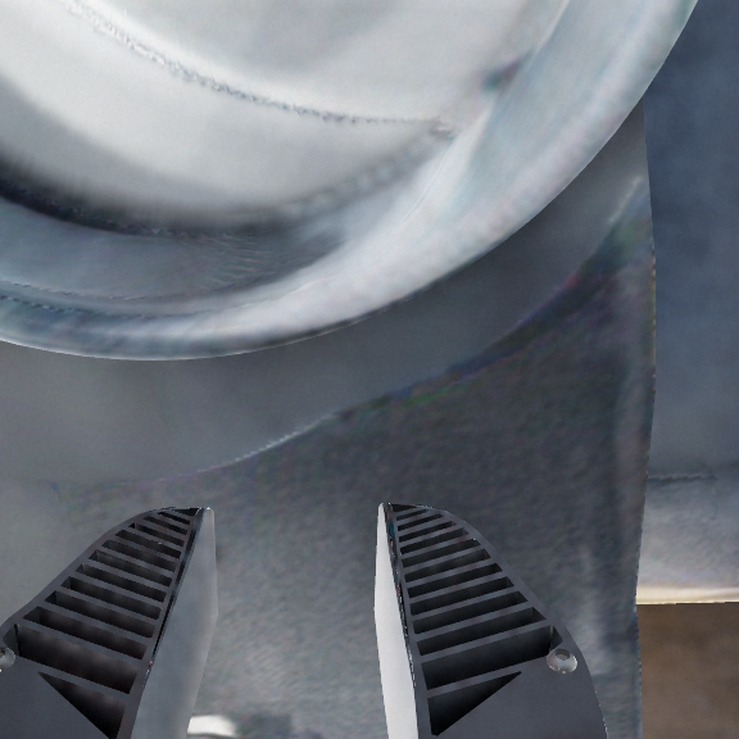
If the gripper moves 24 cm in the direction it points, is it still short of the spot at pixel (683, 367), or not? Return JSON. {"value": false}
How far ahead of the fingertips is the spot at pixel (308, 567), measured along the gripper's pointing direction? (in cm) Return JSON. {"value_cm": 3.9}
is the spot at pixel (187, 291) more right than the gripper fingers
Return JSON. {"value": false}
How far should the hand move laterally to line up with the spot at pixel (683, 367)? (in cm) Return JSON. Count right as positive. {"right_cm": 11.2}
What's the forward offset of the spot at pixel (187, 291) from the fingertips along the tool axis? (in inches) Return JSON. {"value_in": 0.4}
